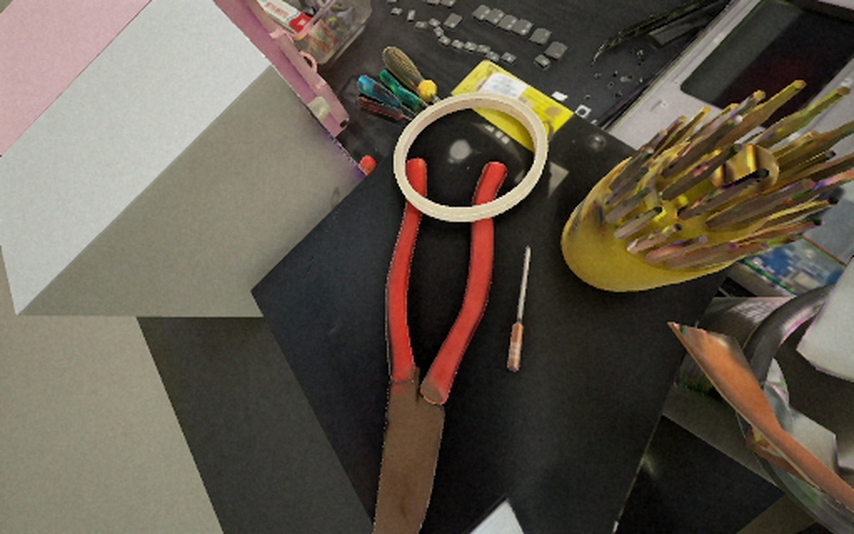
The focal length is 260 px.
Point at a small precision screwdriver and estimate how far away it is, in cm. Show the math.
Location: (514, 339)
Opposite edges: (512, 370), (527, 247)
Size in the image = sqrt((527 - 512)^2 + (370 - 247)^2) = 124 px
True size ≈ 6.3 cm
Depth = focal length * true size / size in the image = 260 * 6.3 / 124 = 13.2 cm
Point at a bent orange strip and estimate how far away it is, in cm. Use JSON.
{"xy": [784, 426], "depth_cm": 7.8}
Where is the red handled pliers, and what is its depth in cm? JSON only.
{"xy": [401, 476], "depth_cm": 12.6}
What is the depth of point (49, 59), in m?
0.156
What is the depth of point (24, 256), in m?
0.113
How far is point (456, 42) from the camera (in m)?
0.263
